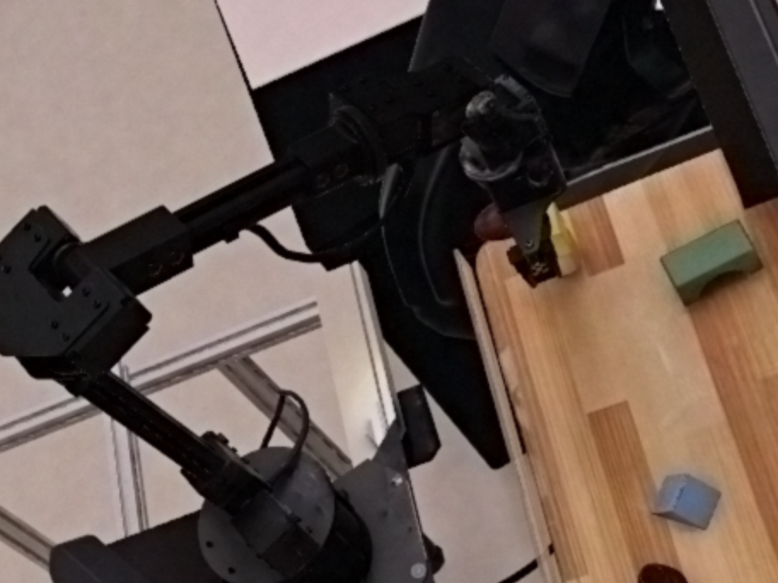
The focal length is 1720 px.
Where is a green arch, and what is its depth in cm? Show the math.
Pixel: (731, 254)
Endpoints: (670, 282), (752, 242)
Apparent span = √((752 − 670)² + (282 − 242)²) = 91 px
Physical span ≈ 6.1 cm
Depth = focal length × physical span ÷ apparent span = 1720 × 6.1 ÷ 91 = 115.3 cm
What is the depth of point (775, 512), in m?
1.128
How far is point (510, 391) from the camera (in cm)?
125.9
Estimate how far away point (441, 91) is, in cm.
99.9
